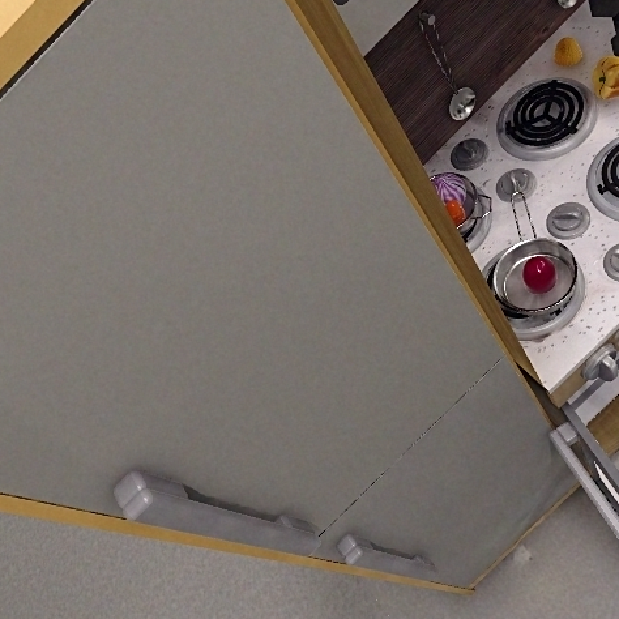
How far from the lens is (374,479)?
25.41 inches

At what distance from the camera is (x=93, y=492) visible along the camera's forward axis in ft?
1.374

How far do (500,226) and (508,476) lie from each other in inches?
13.41

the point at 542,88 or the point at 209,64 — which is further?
the point at 542,88

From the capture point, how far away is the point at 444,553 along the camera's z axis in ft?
3.076

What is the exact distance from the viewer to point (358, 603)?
1302 millimetres

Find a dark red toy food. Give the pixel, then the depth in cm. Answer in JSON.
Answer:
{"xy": [533, 272], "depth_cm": 76.3}

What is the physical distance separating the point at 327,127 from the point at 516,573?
3.580 ft

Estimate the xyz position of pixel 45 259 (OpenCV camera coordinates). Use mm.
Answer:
(-119, -22, 303)

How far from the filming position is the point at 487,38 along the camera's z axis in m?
0.899

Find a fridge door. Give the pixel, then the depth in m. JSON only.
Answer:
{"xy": [487, 502], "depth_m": 0.905}

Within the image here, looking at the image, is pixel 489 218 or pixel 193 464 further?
pixel 489 218

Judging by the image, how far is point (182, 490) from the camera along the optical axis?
1.482 ft

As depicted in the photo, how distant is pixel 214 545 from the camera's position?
54.6 cm

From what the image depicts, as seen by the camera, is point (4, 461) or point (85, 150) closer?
point (85, 150)

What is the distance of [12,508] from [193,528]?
120 mm

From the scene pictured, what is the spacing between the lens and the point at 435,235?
0.480 metres

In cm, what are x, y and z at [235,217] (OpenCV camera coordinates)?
(-3.8, -4.8, 34.9)

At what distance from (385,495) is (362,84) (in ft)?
1.483
